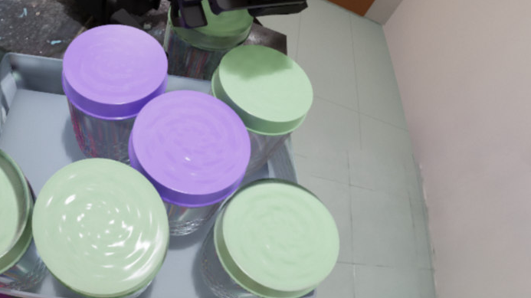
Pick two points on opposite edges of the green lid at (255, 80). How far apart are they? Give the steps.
Physical size ≈ 9.5 cm
Opposite edges: (227, 52), (300, 125)
Size in the image = √((300 − 227)² + (125 − 52)²) = 103 px
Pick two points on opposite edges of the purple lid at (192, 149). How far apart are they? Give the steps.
Physical size ≈ 9.0 cm
Opposite edges: (131, 129), (245, 167)
Size in the image = √((245 − 131)² + (167 − 129)²) = 120 px
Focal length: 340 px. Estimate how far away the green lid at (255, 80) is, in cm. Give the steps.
Distance from the camera = focal length × physical size / size in the image = 340 × 9.5 / 103 = 31.4 cm
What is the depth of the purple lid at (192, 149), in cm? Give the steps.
Distance from the camera = focal length × physical size / size in the image = 340 × 9.0 / 120 = 25.5 cm
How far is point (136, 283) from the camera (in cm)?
17.8
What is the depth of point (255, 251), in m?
0.221
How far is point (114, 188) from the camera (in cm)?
20.5
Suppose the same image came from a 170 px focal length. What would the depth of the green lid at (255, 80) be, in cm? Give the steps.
Distance from the camera = focal length × physical size / size in the image = 170 × 9.5 / 103 = 15.7 cm
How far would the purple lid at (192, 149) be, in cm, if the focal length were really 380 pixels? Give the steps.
Distance from the camera = focal length × physical size / size in the image = 380 × 9.0 / 120 = 28.5 cm
